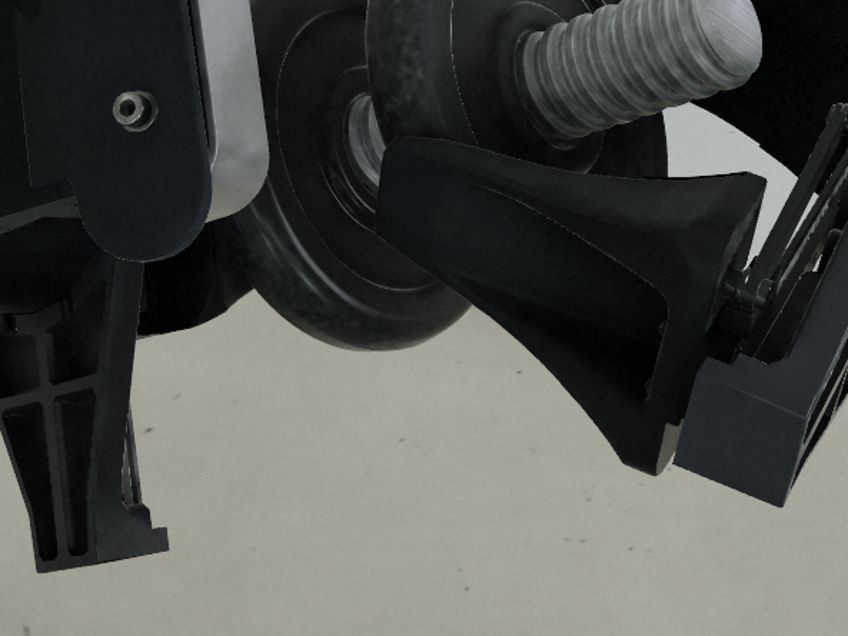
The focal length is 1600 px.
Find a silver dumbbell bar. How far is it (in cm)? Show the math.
Position in the image: (624, 60)
Endpoints: (619, 4), (659, 112)
Span in the image = √((659 − 619)² + (112 − 4)²) = 115 px
Physical span ≈ 2.4 cm
Distance from the camera = focal length × physical span ÷ span in the image = 1600 × 2.4 ÷ 115 = 33.4 cm
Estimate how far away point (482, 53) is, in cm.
32.8
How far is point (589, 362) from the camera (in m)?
0.288
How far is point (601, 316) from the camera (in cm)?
29.4
